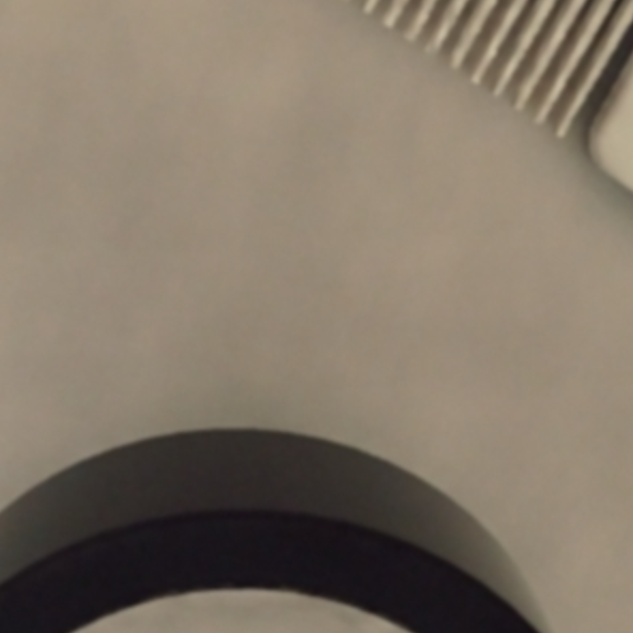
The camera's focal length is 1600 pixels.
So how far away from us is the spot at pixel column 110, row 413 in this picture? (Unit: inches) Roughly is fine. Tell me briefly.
7 inches, roughly.
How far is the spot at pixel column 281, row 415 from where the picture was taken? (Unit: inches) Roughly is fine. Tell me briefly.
About 7 inches.
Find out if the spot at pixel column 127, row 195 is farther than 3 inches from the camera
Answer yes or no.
yes
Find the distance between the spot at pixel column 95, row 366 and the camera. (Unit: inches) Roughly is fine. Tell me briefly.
Around 7 inches.
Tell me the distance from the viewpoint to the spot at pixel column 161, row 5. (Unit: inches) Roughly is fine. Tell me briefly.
6 inches, roughly.
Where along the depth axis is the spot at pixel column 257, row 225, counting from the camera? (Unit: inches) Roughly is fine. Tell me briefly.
I'd estimate 7 inches.
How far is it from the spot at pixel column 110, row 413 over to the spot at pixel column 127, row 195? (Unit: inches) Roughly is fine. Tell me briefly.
Roughly 1 inch in a straight line.
